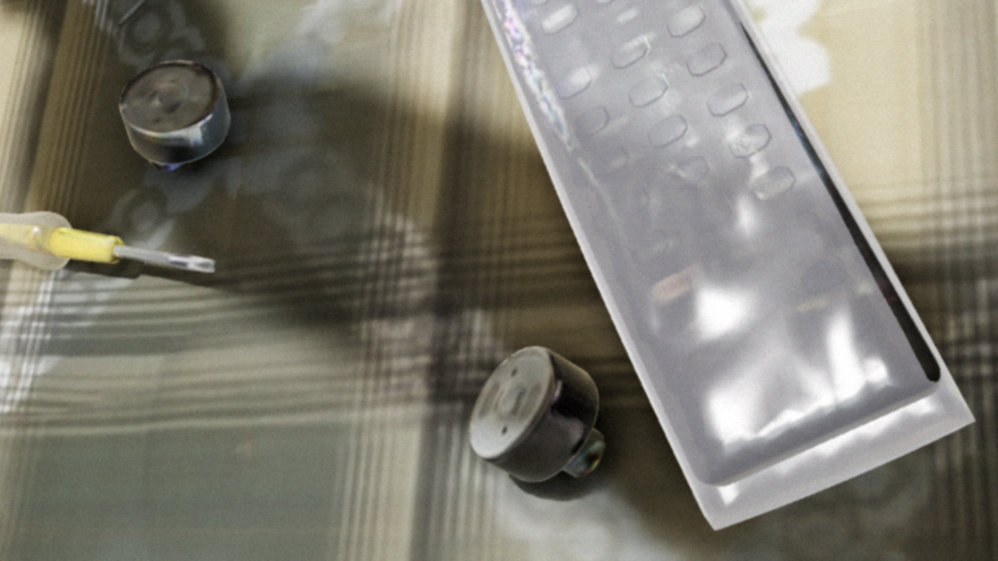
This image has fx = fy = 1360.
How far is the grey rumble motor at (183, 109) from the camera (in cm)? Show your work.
Real size ≈ 2.6 cm
Endpoints: (126, 129), (225, 96)
Apparent size = √((225 − 126)² + (129 − 96)²) = 104 px
Depth = focal length × real size / apparent size = 1360 × 2.6 / 104 = 34.0 cm
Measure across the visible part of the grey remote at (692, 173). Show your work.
Real size ≈ 5.3 cm
Endpoints: (572, 230), (810, 119)
Apparent size = √((810 − 572)² + (230 − 119)²) = 263 px
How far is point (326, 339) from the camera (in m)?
0.321
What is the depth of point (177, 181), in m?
0.360
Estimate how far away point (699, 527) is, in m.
0.267
